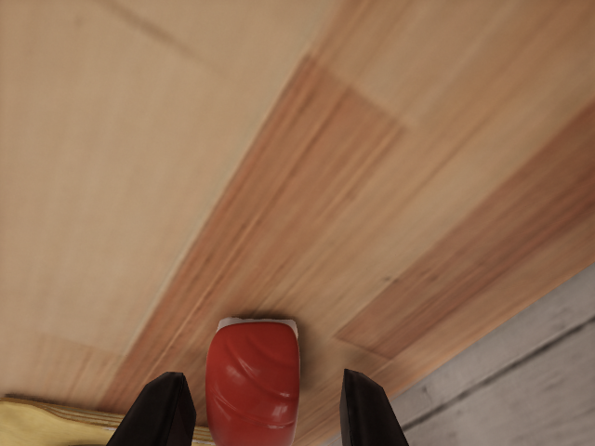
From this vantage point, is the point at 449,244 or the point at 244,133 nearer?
the point at 244,133

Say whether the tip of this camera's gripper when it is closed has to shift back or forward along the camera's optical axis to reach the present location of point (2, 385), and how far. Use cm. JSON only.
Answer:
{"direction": "forward", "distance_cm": 2.2}

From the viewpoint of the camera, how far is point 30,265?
0.329 feet

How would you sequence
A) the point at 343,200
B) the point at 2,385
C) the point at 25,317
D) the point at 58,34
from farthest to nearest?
the point at 2,385 → the point at 25,317 → the point at 343,200 → the point at 58,34

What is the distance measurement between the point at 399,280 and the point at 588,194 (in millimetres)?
56

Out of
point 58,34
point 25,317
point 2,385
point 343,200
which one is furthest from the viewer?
point 2,385

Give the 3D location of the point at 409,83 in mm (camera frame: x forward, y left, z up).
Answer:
(73, -24, 31)

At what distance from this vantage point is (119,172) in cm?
8.3

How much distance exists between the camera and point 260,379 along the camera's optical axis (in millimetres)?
97

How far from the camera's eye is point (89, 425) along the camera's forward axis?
0.465 feet

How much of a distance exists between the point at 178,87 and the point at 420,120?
5.5cm

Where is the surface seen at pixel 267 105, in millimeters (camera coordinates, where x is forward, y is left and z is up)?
(75, 7, 26)

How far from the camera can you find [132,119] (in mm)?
76

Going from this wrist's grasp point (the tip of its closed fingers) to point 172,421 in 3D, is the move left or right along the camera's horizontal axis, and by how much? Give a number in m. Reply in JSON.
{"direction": "left", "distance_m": 0.025}

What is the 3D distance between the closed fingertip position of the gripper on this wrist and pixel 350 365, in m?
0.037

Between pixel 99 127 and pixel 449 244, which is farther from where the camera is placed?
pixel 449 244

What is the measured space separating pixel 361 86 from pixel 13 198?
0.303 ft

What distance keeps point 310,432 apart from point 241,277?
0.361ft

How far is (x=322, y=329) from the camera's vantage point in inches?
4.74

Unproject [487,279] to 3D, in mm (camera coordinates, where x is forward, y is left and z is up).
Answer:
(108, -61, -18)

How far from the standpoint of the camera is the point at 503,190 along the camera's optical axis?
0.089m

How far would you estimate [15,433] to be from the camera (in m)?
0.144

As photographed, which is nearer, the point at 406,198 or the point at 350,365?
the point at 406,198

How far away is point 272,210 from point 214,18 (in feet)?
0.150

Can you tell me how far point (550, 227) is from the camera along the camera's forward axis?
96 mm

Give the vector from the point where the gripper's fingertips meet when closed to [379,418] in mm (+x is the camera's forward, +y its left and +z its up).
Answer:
(-21, -34, 2)

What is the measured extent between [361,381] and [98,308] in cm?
9.0
